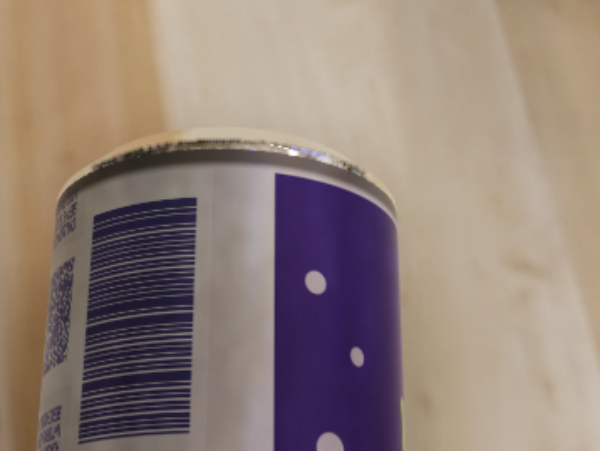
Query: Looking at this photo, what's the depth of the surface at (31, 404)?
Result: 0.203 m
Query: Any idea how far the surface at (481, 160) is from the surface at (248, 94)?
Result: 0.045 m
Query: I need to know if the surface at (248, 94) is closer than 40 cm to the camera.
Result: Yes
